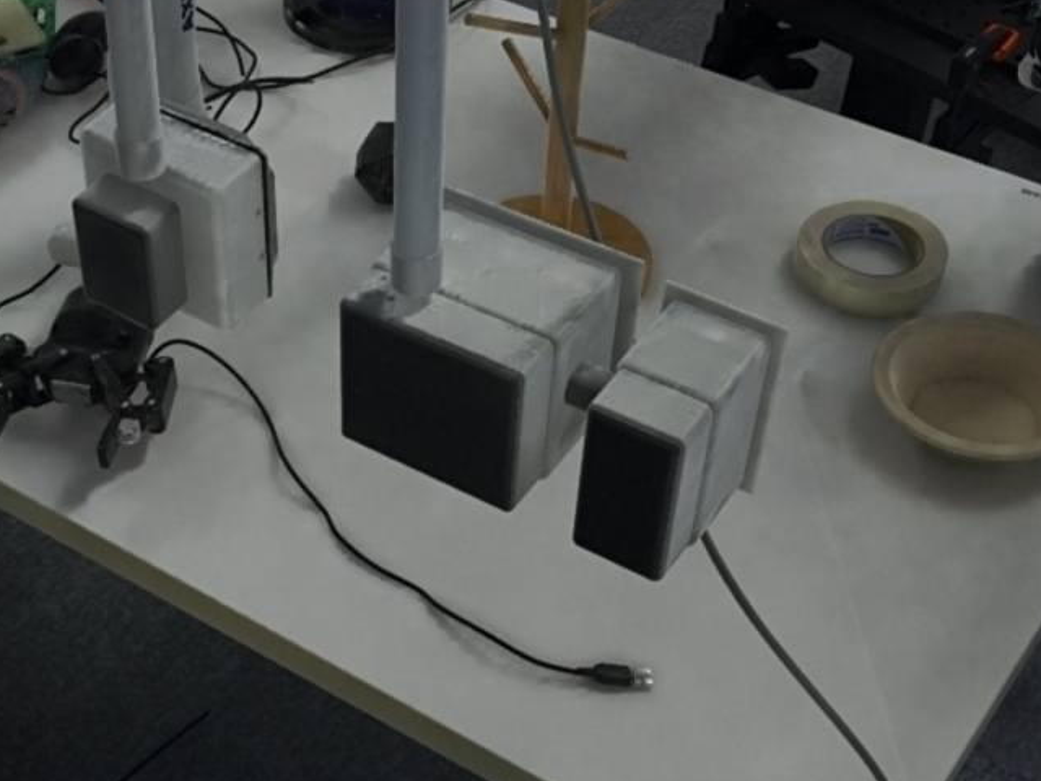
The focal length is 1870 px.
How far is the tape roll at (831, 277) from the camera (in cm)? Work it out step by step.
Real span ≈ 11.5 cm
Edge pixels: (797, 239), (943, 276)
Apparent span = sqrt((943 - 797)^2 + (276 - 239)^2) = 151 px
Depth = focal length * real span / apparent span = 1870 * 11.5 / 151 = 142.4 cm
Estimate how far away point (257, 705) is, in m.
2.167
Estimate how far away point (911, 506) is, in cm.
133.1
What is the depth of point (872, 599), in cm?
127.5
